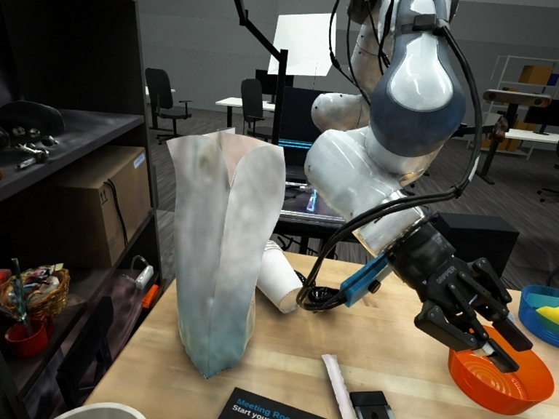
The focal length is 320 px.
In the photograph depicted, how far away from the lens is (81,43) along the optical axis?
3.500 ft

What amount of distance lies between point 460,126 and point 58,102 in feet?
4.983

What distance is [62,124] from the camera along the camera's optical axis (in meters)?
0.812

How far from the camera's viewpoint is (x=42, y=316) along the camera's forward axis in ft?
2.270

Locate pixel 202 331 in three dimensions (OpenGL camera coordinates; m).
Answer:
(-0.090, -0.144, -0.373)

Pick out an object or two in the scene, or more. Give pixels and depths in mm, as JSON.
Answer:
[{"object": "long white strip", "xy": [341, 393], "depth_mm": 383}, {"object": "red mug", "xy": [31, 344], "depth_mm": 656}, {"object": "utensils", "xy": [21, 299], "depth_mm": 647}]

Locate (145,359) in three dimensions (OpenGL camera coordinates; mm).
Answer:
(-177, -198, -417)

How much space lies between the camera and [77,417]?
241 millimetres

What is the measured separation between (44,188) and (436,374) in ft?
3.169

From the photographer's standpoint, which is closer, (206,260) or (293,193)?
(206,260)

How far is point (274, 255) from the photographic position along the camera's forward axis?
1.764 feet

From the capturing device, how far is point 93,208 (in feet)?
2.844

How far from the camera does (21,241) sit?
892 millimetres

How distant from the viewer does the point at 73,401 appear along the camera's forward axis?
0.726 m

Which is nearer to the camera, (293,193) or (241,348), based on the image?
(241,348)

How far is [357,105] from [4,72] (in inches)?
45.05

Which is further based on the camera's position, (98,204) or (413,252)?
(98,204)

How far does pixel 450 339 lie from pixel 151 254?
4.397 ft
